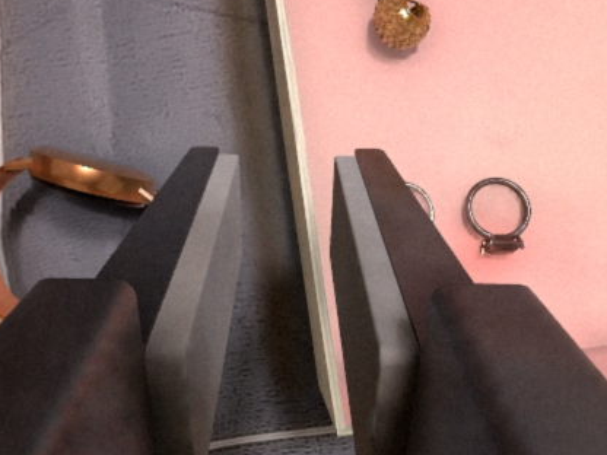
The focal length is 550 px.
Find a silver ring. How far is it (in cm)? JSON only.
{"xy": [495, 248], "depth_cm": 16.1}
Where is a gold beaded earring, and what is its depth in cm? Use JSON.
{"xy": [388, 18], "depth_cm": 15.9}
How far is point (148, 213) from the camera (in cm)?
6.2
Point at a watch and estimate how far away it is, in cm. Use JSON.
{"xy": [133, 181], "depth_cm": 15.2}
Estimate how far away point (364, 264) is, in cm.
5.3
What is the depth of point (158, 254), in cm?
5.3
